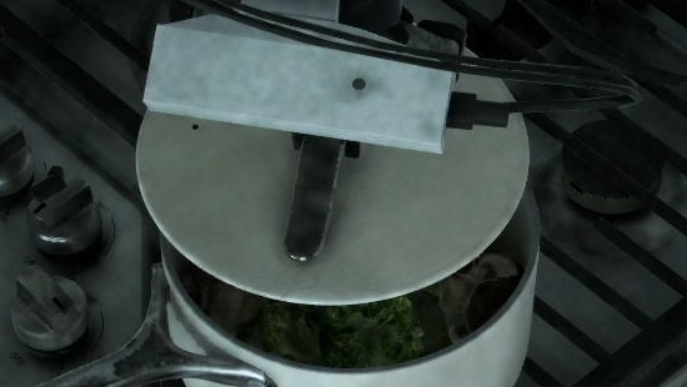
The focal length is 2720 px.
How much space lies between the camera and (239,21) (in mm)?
1042

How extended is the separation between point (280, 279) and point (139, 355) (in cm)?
9.3

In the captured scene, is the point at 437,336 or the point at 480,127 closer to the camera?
the point at 480,127

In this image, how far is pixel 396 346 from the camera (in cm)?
146.6

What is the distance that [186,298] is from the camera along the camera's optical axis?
4.573 feet

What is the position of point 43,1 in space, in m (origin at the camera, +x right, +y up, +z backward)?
(-0.198, 0.126, -1.790)

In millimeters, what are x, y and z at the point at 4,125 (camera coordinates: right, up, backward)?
(-201, 40, -1616)

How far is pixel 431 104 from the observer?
1177 mm

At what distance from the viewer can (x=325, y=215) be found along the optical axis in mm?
1352

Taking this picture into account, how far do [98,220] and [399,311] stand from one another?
0.22 m

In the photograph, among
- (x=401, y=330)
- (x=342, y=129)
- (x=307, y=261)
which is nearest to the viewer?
(x=342, y=129)

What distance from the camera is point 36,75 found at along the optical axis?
1.75m

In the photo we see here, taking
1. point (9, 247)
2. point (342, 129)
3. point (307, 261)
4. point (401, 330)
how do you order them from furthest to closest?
point (9, 247)
point (401, 330)
point (307, 261)
point (342, 129)

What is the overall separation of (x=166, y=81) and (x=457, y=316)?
0.34 metres

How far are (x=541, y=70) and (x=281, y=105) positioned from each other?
0.445ft

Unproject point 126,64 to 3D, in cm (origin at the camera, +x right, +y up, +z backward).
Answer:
(-14.0, 8.3, -175.3)

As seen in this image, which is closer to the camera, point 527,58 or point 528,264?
point 528,264

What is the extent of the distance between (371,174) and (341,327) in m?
0.14

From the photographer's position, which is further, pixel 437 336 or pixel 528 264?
pixel 437 336

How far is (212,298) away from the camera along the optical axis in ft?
4.85

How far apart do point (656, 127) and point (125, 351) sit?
0.47 meters

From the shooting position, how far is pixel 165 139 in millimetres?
1400

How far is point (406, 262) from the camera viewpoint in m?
1.34
